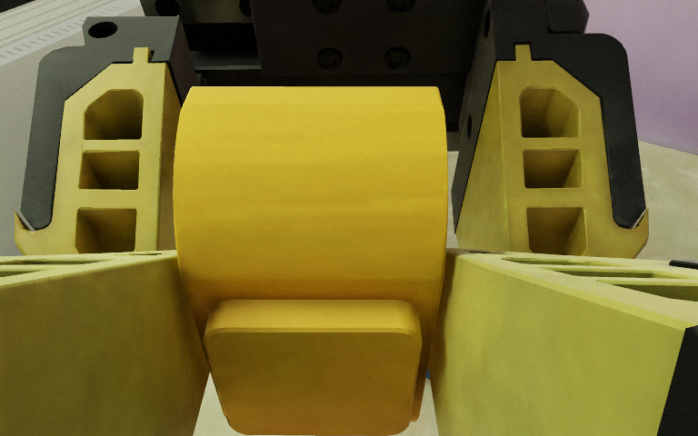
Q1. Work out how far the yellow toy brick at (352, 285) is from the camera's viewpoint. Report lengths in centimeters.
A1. around 6.5 cm

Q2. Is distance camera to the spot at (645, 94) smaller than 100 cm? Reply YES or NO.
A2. YES

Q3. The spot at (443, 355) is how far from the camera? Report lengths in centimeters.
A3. around 6.9 cm

